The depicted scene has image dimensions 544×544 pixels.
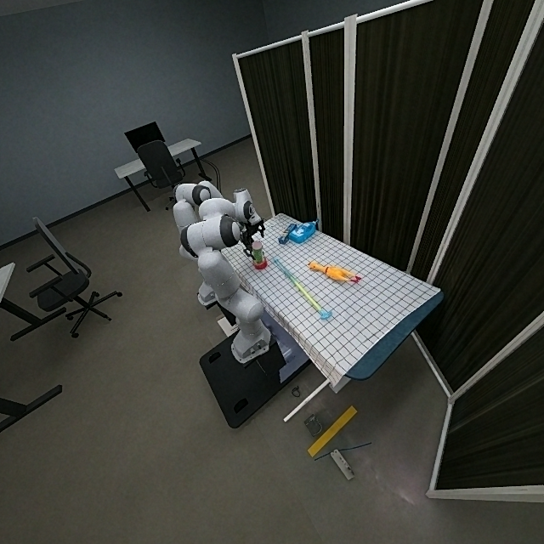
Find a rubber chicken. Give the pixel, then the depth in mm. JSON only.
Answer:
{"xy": [334, 270], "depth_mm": 1377}

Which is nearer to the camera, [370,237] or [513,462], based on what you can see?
[513,462]

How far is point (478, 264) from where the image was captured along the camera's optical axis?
950 millimetres

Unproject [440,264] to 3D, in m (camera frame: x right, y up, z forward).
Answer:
(0.893, 0.038, 1.194)

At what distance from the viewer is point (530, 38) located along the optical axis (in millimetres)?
611

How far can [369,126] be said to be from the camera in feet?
4.12

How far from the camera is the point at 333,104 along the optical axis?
134.0 centimetres

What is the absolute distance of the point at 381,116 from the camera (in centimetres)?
121.2

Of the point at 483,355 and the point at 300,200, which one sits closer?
the point at 483,355

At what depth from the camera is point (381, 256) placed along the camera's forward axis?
190.2 centimetres

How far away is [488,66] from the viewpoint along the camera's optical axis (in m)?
0.85

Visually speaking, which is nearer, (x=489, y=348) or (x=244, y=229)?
(x=489, y=348)

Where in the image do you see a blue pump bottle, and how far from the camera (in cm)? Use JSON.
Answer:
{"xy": [299, 238], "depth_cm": 168.3}

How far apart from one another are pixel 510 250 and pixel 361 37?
109.7cm

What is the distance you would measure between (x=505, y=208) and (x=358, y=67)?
3.006 feet

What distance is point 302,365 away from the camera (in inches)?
64.67

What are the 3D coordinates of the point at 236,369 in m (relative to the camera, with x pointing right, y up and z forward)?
(-0.270, -0.746, 1.729)

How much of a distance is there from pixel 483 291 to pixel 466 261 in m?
0.14

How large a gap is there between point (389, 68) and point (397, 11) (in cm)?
18.1

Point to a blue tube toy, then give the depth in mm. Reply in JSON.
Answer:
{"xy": [321, 311], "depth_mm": 1249}
